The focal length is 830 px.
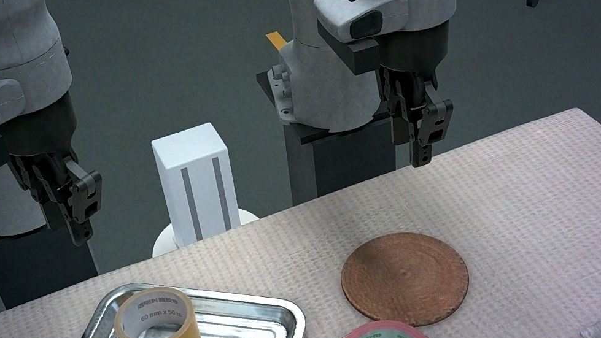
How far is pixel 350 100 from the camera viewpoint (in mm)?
1246

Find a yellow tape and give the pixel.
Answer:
(165,299)

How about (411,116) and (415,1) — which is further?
(411,116)

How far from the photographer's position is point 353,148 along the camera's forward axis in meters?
1.291

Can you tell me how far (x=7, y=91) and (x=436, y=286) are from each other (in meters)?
0.566

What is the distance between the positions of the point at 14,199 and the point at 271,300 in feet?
1.291

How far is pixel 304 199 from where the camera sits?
55.45 inches

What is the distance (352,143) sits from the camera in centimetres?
128.5

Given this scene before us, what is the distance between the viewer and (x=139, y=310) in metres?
0.973

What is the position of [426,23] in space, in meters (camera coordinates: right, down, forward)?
(0.114, -0.132, 0.748)

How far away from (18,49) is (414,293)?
55.5 cm

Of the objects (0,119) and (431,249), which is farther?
(431,249)

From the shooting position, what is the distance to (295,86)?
4.093 feet

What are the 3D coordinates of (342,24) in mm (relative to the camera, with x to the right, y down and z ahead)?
(37, -128, 731)

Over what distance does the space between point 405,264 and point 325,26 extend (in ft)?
1.296

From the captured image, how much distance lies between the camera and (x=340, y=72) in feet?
3.989

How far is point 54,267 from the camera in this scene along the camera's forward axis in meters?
1.203

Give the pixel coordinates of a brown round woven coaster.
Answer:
(388, 286)

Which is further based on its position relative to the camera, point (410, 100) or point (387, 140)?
point (387, 140)
